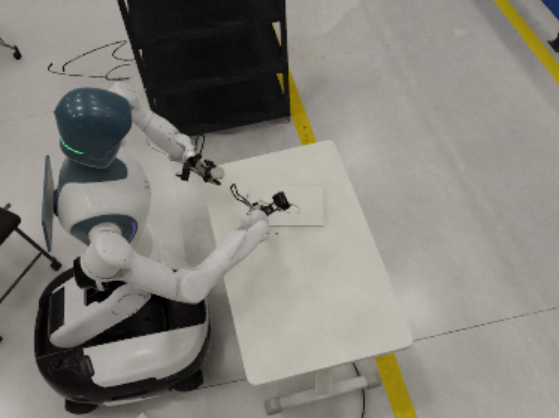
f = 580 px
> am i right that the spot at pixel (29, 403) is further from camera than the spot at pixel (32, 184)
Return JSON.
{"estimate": false}
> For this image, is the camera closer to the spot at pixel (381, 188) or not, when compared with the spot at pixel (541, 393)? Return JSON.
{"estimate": false}
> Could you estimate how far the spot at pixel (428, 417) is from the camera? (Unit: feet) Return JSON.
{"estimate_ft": 8.0}
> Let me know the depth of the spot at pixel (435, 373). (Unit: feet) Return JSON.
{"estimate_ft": 8.4}
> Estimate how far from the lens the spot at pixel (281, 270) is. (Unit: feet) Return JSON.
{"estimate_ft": 7.2}
